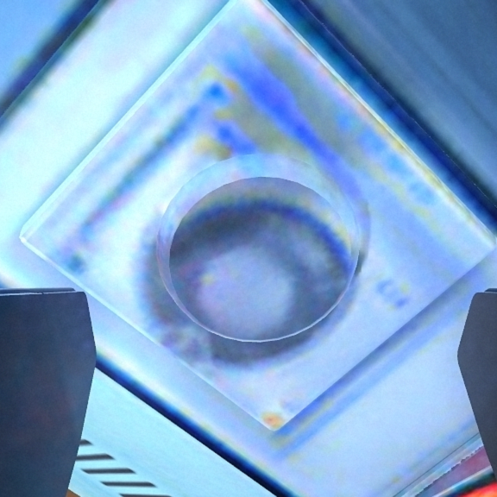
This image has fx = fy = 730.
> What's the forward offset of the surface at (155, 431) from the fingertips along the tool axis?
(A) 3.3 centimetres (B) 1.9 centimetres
(B)
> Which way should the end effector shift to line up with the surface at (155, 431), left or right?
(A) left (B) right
(A)
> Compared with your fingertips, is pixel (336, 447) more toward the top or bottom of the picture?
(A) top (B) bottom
(B)
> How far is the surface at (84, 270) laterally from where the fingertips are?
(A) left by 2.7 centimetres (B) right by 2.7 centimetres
(A)
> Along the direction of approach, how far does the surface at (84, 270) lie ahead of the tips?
1.7 centimetres
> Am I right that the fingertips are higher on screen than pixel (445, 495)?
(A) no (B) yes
(B)
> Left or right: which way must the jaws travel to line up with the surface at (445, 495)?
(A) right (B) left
(A)
